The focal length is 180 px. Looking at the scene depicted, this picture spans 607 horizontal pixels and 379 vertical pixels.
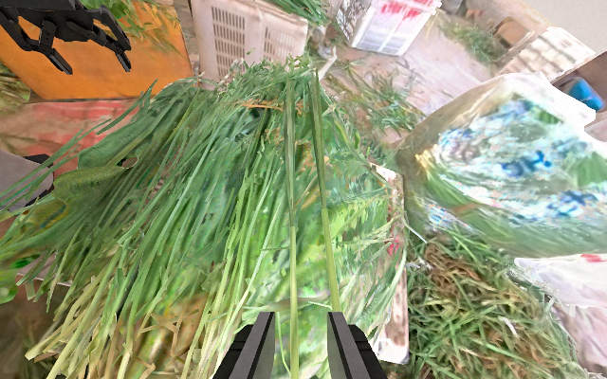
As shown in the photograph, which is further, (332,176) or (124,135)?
(124,135)

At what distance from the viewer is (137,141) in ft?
0.944

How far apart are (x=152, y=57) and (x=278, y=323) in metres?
0.933

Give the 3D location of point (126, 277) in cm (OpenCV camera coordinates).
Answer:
(-15.0, 7.4, 15.5)

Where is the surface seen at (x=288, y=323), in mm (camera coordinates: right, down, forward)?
(-11, 101, 137)

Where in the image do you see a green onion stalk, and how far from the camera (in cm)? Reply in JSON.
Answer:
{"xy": [291, 190], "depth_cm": 17.9}

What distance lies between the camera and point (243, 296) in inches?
5.78

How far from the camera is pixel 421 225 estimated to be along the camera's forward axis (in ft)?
2.252

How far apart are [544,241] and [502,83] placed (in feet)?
1.455

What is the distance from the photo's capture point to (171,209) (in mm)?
187

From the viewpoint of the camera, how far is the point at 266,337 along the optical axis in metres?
0.067

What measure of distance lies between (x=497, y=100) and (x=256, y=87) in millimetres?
636

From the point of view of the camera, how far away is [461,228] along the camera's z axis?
0.618 metres

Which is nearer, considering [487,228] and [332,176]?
[332,176]

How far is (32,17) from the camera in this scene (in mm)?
281

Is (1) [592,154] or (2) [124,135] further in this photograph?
(1) [592,154]

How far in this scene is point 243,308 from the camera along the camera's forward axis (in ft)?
0.464

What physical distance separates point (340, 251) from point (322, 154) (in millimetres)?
104
